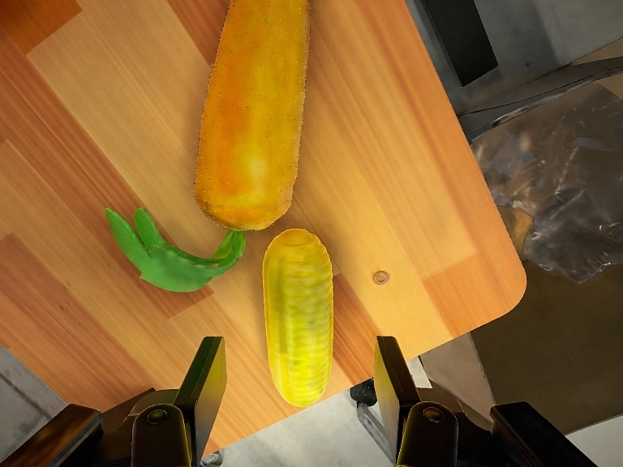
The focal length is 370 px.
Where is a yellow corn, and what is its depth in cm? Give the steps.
Position in the image: (306, 367)
Endpoints: (265, 319), (332, 316)
Apparent size = sqrt((332 - 265)^2 + (319 - 316)^2) = 67 px
Actual size ≈ 3.0 cm
Distance from the camera = focal length * actual size / apparent size = 370 * 3.0 / 67 = 16.6 cm
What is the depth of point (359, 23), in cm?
14.4
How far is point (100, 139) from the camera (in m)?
0.16
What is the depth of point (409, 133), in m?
0.16
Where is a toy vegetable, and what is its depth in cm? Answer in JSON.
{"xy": [242, 152], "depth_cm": 12.5}
